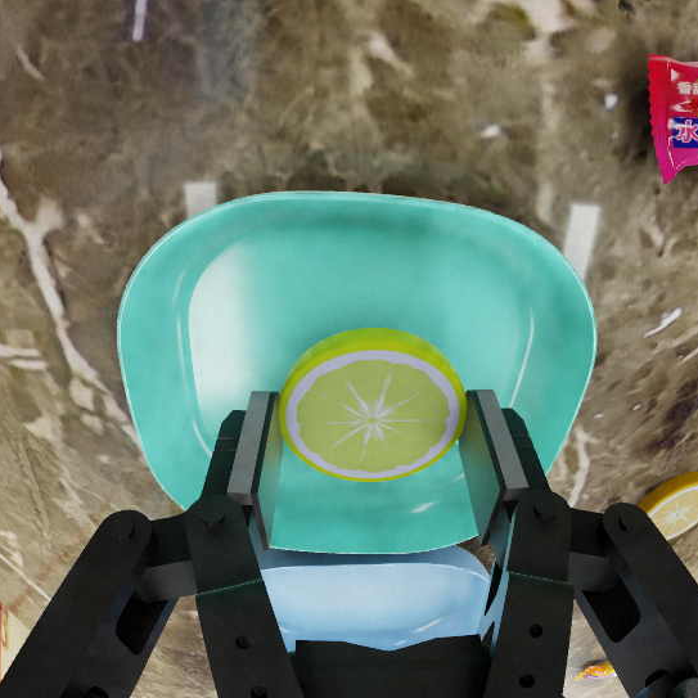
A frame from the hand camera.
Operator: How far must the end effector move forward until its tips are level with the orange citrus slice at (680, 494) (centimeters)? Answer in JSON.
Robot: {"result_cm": 1.9}
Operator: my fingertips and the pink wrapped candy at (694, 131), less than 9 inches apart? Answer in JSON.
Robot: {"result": true}
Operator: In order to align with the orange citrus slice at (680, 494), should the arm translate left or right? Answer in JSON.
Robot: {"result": "right"}
